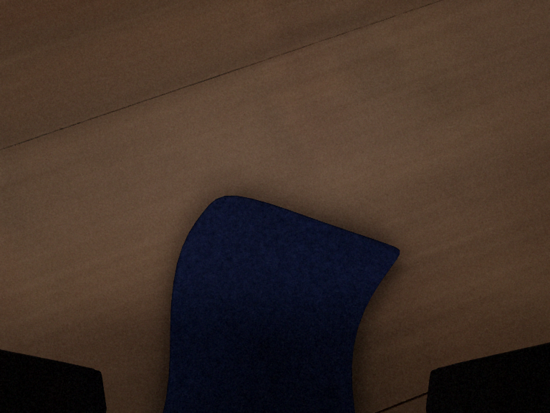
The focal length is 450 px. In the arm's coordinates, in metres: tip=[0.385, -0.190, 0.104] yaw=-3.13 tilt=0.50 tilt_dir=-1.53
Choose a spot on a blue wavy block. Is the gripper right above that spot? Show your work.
Blue wavy block: at (230, 304)
Spot straight below the gripper: (271, 357)
Error right in the picture ≈ -0.014 m
Error up in the picture ≈ 0.018 m
Picture right, in the arm's axes = (cos(yaw), sin(yaw)) = (cos(-3.13), sin(-3.13)) = (-1.000, -0.012)
Picture up, in the arm's axes = (-sin(yaw), cos(yaw)) = (0.012, -1.000)
Move = error right · picture right + error up · picture up = -0.014 · (-1.000, -0.012) + 0.018 · (0.012, -1.000) = (0.014, -0.018) m
Target = tip + move = (0.385, -0.190) + (0.014, -0.018) = (0.399, -0.208) m
Distance to move = √(0.014² + (-0.018)²) = 0.023 m
Lined up (within 0.02 m)? 0.023 ≥ 0.02, so no
